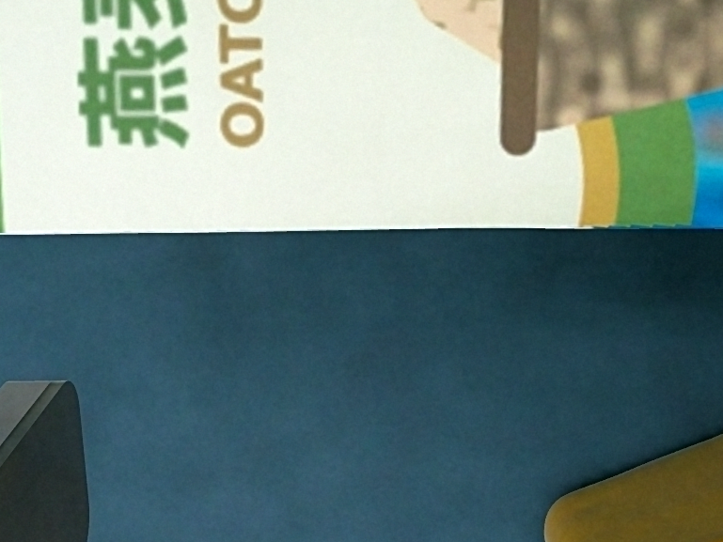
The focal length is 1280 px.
Operator: Does point 39,316 sit beyond the 10 centimetres mark from the camera?
Robot: Yes
Operator: Tell me how much more distant point 694,139 is than point 51,405. Answer in cm.
Robot: 4 centimetres
Operator: Please tell me the depth of point 556,216 as seen from the camera. Answer in cm.
Robot: 18 centimetres
Operator: Would you say point 173,154 is behind point 185,306, depth-wise, from the camera's view?
Robot: No
Operator: How much is the distance from point 443,456 to point 185,306, in cm?
Robot: 6 centimetres
Operator: 20 centimetres — is point 443,456 closer than that to the camera?
Robot: No
